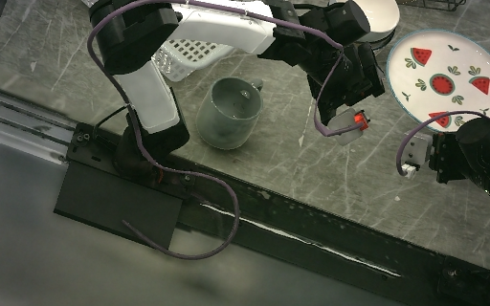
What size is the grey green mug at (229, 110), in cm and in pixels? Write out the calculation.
True size ≈ 11.6 cm
Endpoints: (212, 145), (245, 79)
Apparent size = sqrt((245 - 212)^2 + (145 - 79)^2) = 74 px
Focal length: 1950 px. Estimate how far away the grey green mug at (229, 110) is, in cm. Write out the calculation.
Depth = focal length * true size / apparent size = 1950 * 11.6 / 74 = 305.7 cm
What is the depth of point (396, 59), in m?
3.083
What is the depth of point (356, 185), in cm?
311.2
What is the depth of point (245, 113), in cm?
309.6
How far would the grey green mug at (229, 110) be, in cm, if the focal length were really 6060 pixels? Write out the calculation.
Depth = focal length * true size / apparent size = 6060 * 11.6 / 74 = 949.9 cm
